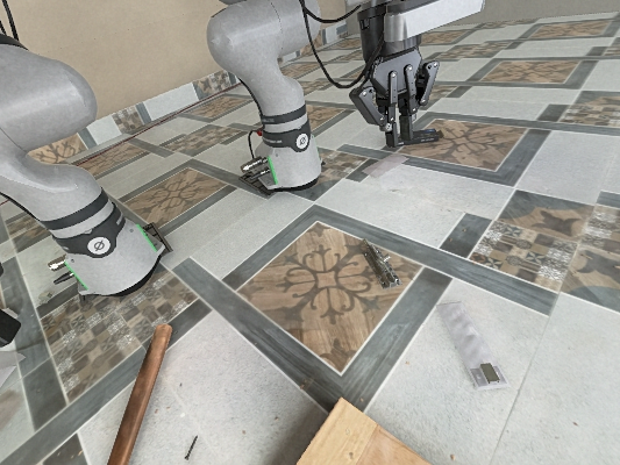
how far away is the surface at (314, 190) from the camera in this shot
(Unit: m) Answer: Around 0.790 m.
Estimate the distance that separates the metal tower bolt at (377, 258) and the translucent plastic packet at (456, 322). (Unit: m) Answer: Looks like 0.164 m.
Which of these two is further from the camera: the metal tower bolt at (377, 258), the curved brown rod at (137, 412)? Answer: The metal tower bolt is further.
Quick check: how far is the surface at (41, 158) from the curved brown rod at (137, 412) (m)? Answer: My estimate is 1.419 m.
Looking at this photo, is the translucent plastic packet at (456, 322) or the surface at (34, 42) farther from where the picture was taken? Answer: The surface at (34, 42) is further.
Which one's nearer, the surface at (41, 158) or the surface at (536, 14)? Answer: The surface at (41, 158) is in front.
